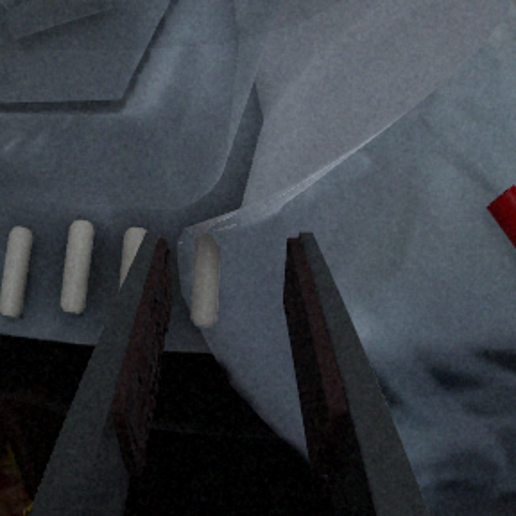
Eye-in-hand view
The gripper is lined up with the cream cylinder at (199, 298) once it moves 9 mm left and 23 mm down.
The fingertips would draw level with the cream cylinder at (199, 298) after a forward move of 20 mm.
